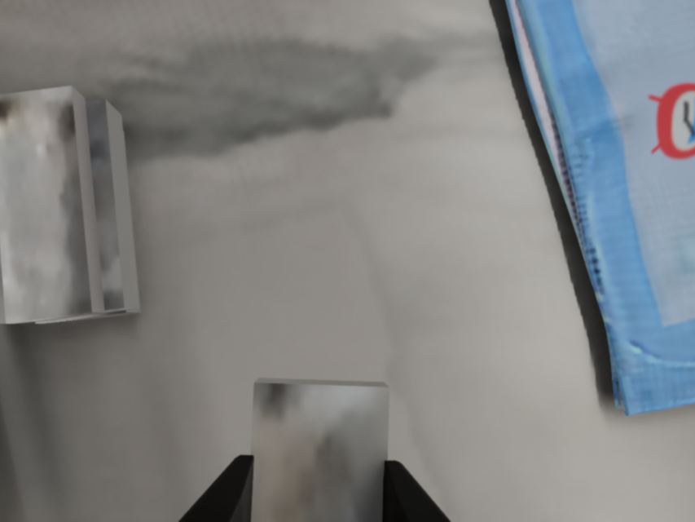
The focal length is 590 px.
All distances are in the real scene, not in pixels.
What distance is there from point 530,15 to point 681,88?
0.07 meters

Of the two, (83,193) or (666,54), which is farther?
(666,54)

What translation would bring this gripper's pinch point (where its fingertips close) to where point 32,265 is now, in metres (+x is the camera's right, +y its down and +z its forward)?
(-0.101, -0.040, 0.085)

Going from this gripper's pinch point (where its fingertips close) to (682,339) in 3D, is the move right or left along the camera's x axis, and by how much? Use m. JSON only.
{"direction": "right", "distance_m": 0.134}

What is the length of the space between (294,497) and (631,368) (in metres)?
0.17

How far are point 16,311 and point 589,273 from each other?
0.700ft

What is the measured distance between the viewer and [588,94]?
242 millimetres

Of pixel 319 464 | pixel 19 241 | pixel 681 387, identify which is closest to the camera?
pixel 319 464

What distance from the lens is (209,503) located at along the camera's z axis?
8.4 cm

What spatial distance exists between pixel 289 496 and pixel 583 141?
0.19 m

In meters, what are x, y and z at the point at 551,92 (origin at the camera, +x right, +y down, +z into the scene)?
(0.083, -0.069, 0.245)

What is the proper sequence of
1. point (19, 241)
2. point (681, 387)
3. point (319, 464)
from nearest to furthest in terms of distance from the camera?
point (319, 464) → point (19, 241) → point (681, 387)

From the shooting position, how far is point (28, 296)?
7.67 inches

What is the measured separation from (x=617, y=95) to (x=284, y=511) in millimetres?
212

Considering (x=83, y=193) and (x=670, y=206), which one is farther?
(x=670, y=206)

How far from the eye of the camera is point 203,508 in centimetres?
8.3

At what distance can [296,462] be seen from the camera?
0.11m

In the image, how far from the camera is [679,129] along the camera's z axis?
240 mm

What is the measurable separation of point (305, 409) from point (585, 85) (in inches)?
7.73

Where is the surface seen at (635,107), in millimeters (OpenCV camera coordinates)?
(114, -61, 240)

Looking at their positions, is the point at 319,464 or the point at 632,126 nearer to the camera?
the point at 319,464

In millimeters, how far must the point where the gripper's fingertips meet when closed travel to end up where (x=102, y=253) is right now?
136

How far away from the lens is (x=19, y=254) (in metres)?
0.20

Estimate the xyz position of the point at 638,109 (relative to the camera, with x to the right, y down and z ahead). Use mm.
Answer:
(115, -60, 240)

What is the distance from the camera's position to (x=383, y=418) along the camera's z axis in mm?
108

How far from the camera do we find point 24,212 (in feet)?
0.65
